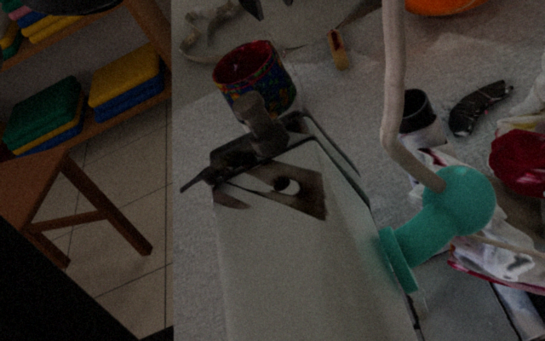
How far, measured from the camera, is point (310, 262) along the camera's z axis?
266 millimetres

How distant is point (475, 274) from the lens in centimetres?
44.1

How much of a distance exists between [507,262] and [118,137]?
2325 millimetres

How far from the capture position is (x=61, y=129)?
2.496 metres

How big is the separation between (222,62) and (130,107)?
5.899ft

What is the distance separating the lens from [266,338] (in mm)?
249

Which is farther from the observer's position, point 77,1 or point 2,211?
point 2,211

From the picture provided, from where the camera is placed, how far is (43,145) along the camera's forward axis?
99.38 inches

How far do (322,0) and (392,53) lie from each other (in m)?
0.736

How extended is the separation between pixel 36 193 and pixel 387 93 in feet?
4.784

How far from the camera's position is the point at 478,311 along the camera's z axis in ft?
1.524

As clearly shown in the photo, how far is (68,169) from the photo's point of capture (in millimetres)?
1696

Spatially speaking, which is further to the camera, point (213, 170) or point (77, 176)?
point (77, 176)

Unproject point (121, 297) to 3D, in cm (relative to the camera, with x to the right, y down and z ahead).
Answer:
(-45.3, 38.2, 185.9)

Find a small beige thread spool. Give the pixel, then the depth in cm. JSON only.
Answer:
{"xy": [339, 52], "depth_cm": 76.8}

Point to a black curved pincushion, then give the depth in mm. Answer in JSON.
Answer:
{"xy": [477, 101], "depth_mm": 610}

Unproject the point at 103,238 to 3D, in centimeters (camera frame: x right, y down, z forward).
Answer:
(-57.7, 23.1, 211.6)

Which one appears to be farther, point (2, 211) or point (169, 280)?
point (169, 280)

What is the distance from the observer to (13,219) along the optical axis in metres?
1.534
